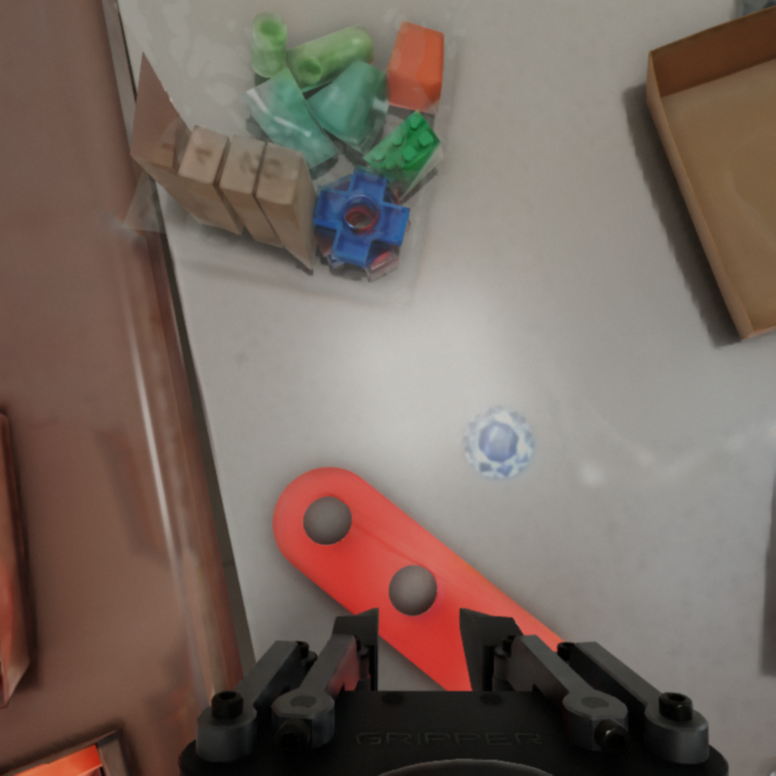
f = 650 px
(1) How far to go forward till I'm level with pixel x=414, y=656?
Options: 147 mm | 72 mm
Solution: 72 mm
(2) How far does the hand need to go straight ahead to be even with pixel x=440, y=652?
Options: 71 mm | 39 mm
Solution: 71 mm
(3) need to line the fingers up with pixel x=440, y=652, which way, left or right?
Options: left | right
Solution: right
